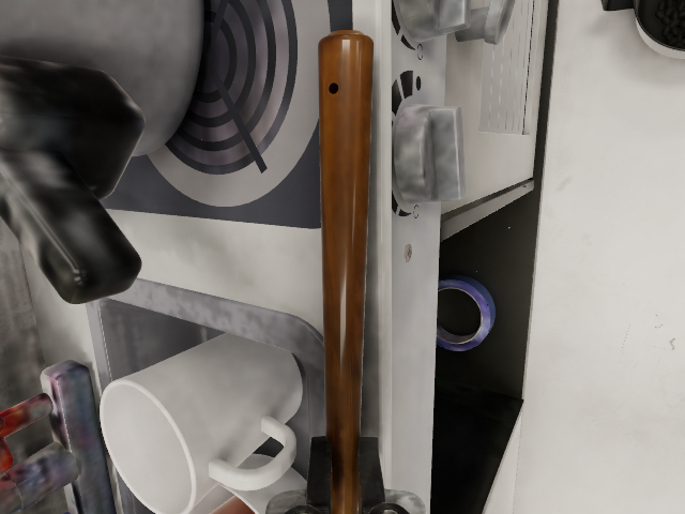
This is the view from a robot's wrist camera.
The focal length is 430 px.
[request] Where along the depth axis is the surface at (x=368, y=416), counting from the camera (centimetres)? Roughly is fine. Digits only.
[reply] 17
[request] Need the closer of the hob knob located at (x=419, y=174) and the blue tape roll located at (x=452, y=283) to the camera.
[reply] hob knob
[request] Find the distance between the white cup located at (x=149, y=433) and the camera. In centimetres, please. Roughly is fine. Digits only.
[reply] 24
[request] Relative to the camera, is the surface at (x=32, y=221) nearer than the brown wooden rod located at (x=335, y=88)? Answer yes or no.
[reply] yes
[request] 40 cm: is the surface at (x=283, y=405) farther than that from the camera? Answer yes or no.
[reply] no
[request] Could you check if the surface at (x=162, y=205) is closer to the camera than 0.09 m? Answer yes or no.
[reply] no
